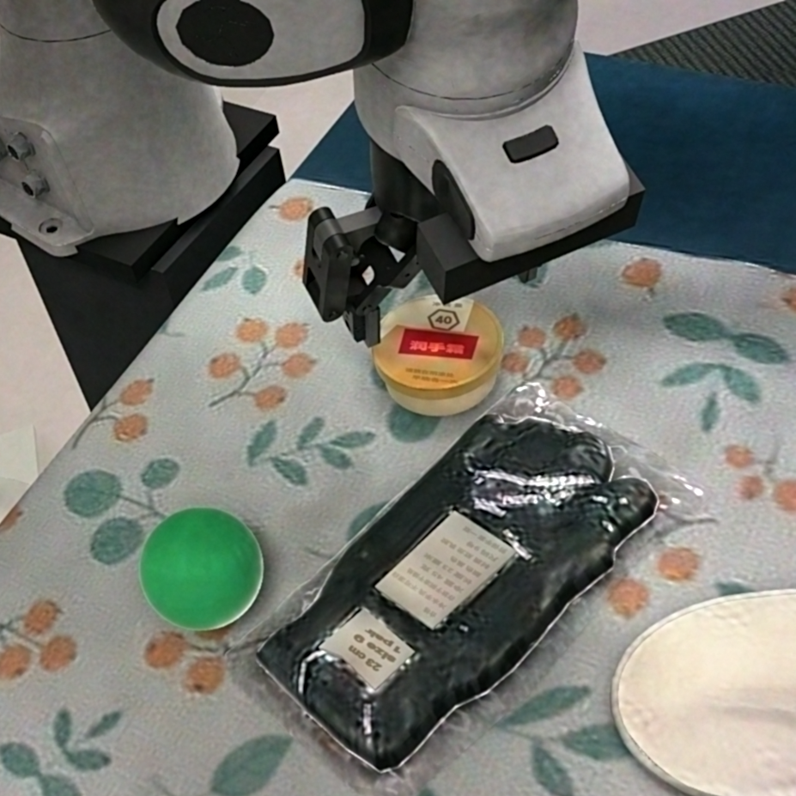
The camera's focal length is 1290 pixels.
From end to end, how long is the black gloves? It's about 24.0 centimetres long.
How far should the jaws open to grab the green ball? Something like 6.1 centimetres.
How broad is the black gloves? My estimate is 12.1 centimetres.
